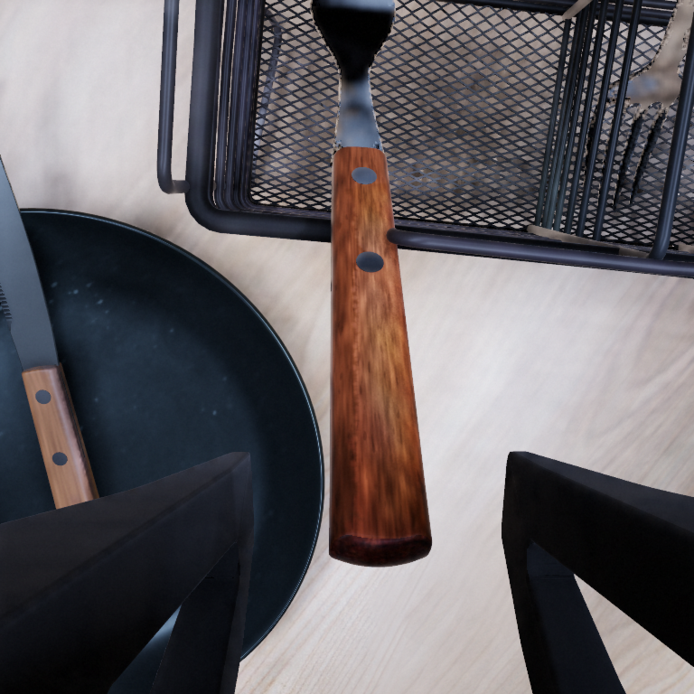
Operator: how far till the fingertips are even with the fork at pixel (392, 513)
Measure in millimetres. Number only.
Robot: 9
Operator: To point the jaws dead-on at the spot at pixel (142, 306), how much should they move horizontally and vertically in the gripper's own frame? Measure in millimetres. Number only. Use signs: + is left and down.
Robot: [86, 30]
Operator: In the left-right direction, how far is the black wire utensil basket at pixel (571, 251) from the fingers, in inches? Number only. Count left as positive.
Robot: -1.6
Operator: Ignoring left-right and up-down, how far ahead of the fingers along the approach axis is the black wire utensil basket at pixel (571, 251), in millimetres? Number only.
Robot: 55
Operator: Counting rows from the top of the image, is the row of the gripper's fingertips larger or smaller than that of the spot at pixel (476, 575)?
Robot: smaller
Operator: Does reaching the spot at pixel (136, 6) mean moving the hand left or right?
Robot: left
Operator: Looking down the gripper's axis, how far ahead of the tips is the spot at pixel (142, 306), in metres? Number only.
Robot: 0.190
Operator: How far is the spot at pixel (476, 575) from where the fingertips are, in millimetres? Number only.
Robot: 246
